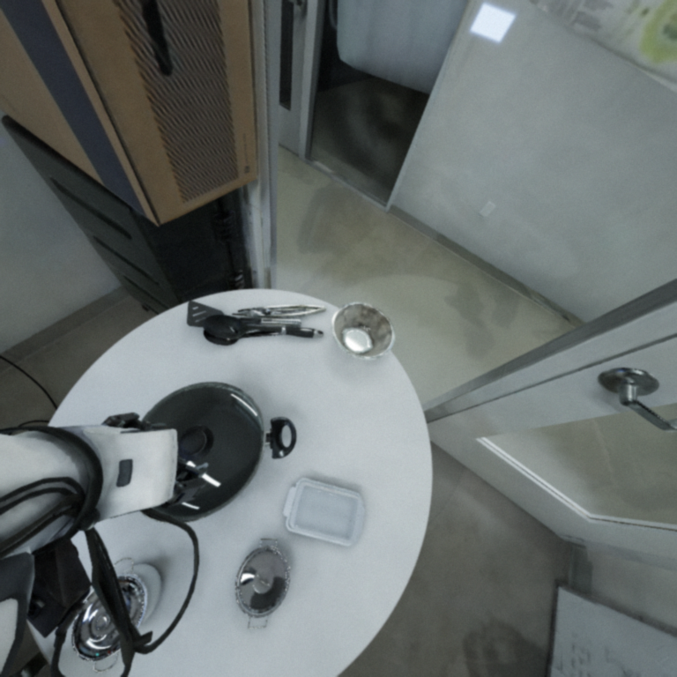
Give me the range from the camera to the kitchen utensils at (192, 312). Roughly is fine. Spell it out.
Twenty-seven inches
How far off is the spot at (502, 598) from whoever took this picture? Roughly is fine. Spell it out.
Forty-five inches
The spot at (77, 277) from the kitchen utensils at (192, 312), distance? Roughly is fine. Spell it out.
Forty inches
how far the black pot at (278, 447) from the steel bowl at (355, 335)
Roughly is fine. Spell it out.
Seventeen inches
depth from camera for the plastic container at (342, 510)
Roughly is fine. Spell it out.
Twenty inches
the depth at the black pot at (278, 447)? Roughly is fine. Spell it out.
Twenty inches
